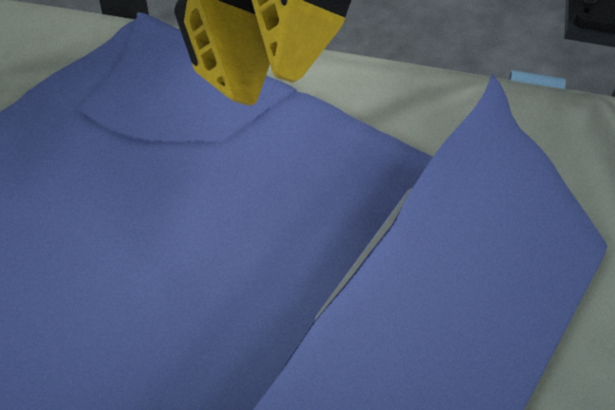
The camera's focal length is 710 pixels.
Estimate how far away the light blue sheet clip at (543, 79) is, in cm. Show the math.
Physical size ≈ 5.1 cm
Opposite edges: (509, 74), (565, 83)
Apparent size = √((565 − 509)² + (83 − 74)²) = 57 px
Distance = focal length × physical size ÷ apparent size = 710 × 5.1 ÷ 57 = 63.5 cm
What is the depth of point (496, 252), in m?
0.458
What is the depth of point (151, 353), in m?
0.467
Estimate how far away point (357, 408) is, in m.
0.373
